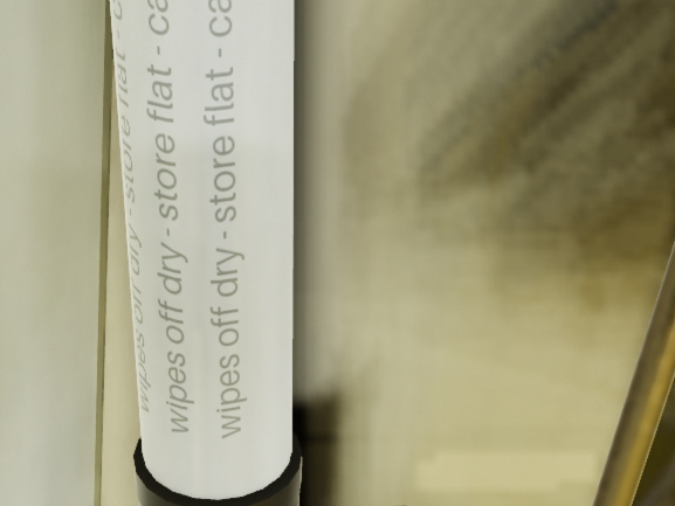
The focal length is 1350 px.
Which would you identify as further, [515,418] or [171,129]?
[515,418]

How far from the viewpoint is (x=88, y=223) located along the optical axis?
0.457ft

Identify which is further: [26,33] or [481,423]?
[481,423]

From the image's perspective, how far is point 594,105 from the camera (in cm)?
11.8

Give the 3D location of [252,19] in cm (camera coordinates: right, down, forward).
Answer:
(-0.7, -1.9, 11.0)

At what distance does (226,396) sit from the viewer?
128mm

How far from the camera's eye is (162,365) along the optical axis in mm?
127

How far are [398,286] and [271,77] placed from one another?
0.097ft

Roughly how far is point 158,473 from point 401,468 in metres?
0.03

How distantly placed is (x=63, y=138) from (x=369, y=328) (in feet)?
0.12

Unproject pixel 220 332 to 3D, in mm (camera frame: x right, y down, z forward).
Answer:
(-11, 7, 124)

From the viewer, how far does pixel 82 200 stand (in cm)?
13.6

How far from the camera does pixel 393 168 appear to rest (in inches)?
5.02

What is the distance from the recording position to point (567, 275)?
12.7 centimetres

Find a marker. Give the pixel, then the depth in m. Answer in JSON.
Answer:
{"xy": [193, 385], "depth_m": 0.127}

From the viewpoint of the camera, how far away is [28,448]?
0.14 m

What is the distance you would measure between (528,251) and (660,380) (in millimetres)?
17
